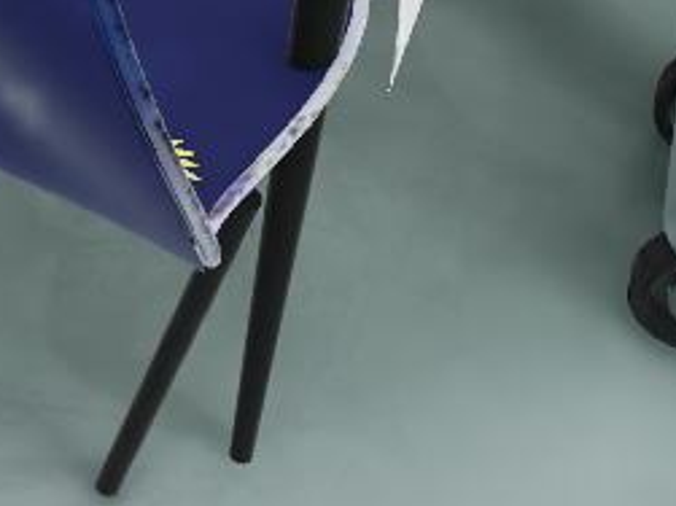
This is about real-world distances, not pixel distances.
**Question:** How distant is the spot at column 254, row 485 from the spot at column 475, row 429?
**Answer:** approx. 0.25 meters

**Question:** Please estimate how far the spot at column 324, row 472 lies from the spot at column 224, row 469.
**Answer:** approx. 0.10 meters

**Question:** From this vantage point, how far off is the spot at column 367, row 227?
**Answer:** approx. 1.62 meters

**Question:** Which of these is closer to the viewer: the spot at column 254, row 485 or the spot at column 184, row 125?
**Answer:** the spot at column 184, row 125

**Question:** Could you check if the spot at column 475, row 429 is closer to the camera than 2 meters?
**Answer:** yes

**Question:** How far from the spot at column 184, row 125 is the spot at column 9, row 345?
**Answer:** approx. 0.48 meters

